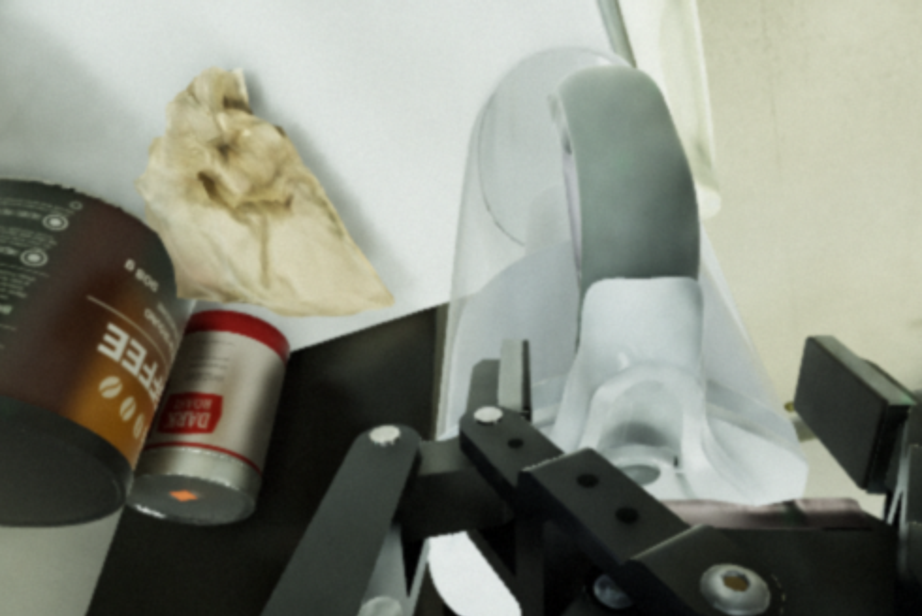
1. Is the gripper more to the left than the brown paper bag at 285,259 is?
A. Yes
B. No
B
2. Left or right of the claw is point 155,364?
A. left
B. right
A
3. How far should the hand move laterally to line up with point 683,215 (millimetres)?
6 mm to the right
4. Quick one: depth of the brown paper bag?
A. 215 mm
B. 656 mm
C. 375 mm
C
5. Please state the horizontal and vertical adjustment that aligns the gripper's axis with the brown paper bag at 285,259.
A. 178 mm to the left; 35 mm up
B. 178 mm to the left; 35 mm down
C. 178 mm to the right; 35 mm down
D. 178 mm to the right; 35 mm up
B
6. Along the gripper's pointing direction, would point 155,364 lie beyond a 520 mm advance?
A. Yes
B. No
B
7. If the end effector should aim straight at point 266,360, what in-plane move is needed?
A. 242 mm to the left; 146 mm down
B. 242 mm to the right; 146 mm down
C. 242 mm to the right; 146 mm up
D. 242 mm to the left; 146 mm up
A
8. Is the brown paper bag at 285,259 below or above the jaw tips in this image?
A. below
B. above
B
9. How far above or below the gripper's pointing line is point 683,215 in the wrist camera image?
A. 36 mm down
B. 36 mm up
B
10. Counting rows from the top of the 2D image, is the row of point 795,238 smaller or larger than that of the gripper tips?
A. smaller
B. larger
A
